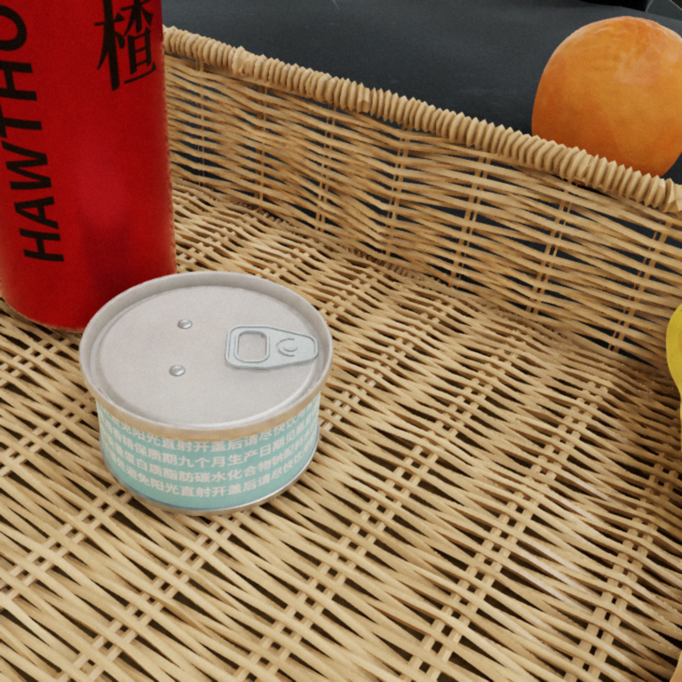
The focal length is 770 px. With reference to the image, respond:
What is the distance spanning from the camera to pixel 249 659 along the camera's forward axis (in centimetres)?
16.3

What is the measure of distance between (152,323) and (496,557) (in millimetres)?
104

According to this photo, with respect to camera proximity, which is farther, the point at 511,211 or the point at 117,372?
the point at 511,211

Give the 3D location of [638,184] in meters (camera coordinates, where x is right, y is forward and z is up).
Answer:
(0.085, 0.222, 0.045)

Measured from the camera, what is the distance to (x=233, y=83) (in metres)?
0.283

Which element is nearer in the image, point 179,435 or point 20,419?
point 179,435

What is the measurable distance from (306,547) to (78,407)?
77 mm

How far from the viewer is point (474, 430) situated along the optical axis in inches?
8.90

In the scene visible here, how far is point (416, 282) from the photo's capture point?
0.279 m

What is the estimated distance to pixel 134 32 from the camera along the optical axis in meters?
0.189

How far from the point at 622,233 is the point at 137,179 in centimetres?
14.2

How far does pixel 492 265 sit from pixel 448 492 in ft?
0.297

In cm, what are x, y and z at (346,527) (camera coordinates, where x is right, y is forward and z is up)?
(0.1, 19.3, -4.7)

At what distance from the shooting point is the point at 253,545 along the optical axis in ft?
0.607

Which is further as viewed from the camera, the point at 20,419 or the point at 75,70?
the point at 20,419

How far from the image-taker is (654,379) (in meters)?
0.247

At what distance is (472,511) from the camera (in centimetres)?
19.8
